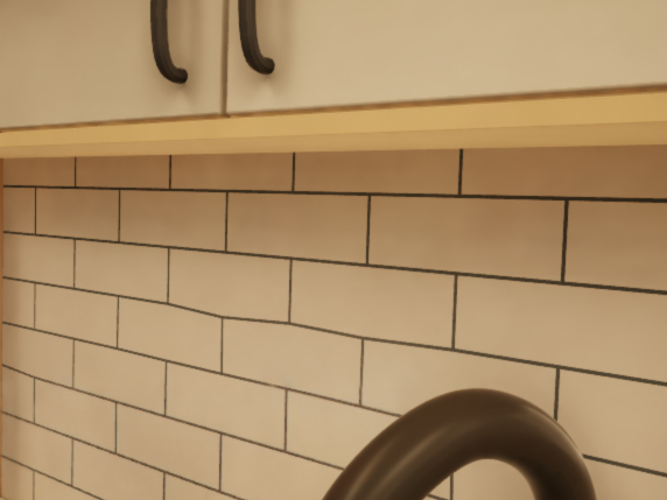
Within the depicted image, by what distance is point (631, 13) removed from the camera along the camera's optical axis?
178 millimetres

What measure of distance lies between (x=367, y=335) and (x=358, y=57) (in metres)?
0.144

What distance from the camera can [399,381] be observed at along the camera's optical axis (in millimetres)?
300

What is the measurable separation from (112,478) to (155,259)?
0.541ft

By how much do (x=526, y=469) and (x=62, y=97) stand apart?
1.003 feet

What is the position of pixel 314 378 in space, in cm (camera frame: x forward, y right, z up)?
(32.8, -1.0, -7.1)

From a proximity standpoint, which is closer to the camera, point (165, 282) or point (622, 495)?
point (622, 495)

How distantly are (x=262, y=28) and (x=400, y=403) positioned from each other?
7.60 inches

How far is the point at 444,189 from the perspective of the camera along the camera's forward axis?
0.922 ft

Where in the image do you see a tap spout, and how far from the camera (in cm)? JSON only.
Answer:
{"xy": [416, 438], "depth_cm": 17.7}

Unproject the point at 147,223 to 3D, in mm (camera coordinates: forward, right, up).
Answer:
(397, -124, 18)

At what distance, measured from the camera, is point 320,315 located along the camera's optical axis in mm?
324

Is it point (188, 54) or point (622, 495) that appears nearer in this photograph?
point (622, 495)

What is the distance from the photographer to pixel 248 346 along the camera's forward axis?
0.353m

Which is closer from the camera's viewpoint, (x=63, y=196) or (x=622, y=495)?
(x=622, y=495)

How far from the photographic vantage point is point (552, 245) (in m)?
0.255

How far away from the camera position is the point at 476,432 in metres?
0.183

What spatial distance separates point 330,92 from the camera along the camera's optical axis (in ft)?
0.787
